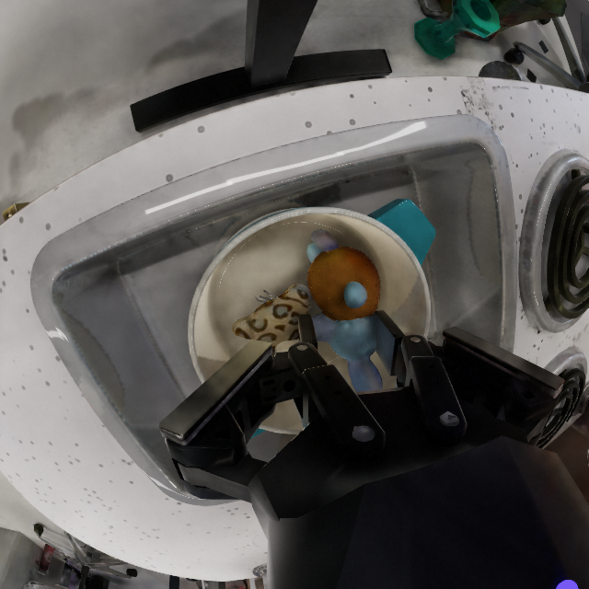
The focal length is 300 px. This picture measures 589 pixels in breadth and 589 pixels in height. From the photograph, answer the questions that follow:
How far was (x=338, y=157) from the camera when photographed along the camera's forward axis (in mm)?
110

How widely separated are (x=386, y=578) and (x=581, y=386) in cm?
33.0

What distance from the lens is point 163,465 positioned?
15.0 cm

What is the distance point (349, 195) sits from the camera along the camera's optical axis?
185 millimetres

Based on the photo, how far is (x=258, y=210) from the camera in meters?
0.179

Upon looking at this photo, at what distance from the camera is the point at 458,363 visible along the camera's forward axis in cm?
11.5

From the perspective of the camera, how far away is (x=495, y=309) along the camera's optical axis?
15.8 cm

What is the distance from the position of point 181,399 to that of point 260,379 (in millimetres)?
124

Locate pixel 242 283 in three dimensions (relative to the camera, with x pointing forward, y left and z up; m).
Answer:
(0.185, 0.032, 0.007)

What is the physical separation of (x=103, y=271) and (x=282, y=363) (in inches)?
4.73

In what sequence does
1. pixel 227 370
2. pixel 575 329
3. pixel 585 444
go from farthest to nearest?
pixel 585 444, pixel 575 329, pixel 227 370

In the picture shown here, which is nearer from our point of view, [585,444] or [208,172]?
[208,172]

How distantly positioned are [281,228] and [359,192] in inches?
2.24

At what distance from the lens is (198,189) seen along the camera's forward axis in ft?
0.348

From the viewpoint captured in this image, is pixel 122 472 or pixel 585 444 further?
pixel 585 444

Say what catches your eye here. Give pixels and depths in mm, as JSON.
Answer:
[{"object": "plush toy", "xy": [357, 297], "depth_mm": 142}, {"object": "green stand", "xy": [431, 41], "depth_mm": 545}]

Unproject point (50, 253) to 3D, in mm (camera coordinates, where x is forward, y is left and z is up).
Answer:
(101, 107, 18)

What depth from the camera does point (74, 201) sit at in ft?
0.323
